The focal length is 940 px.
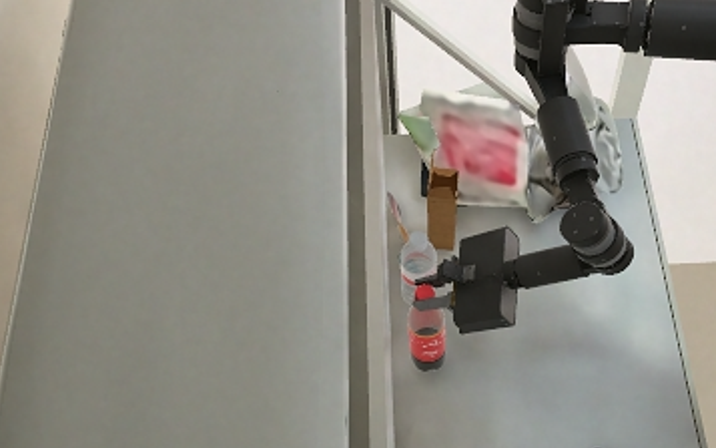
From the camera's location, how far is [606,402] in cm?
153.8

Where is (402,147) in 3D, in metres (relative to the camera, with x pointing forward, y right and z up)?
(1.865, 0.084, 0.148)

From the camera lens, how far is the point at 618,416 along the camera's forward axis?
1.523m

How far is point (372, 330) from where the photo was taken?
1.188m

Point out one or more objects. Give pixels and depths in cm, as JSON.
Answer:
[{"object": "cola bottle", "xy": [424, 360], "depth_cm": 152.2}, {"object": "flat pack", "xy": [468, 137], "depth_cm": 179.3}, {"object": "cardboard box", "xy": [442, 189], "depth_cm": 159.6}]

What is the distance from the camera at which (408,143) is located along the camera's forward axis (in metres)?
1.870

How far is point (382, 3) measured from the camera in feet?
5.267

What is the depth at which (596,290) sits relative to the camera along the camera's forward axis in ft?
5.435

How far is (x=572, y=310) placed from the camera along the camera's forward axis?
1637 millimetres

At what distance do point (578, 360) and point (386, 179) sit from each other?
1.652 feet

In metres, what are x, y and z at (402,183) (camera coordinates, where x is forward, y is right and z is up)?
(1.816, 0.083, 0.075)

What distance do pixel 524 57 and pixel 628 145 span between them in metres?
0.512

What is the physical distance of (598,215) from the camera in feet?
3.850
